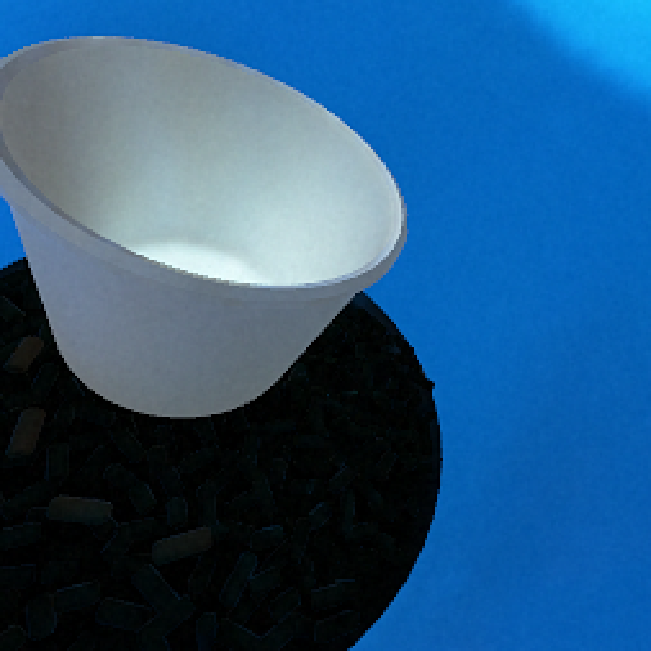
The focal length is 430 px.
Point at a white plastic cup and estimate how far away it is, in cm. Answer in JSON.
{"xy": [186, 310], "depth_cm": 7.3}
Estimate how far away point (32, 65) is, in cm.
8.3
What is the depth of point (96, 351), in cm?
9.0
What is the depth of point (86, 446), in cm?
10.5
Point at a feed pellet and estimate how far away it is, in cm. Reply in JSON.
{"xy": [83, 508], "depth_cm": 9.1}
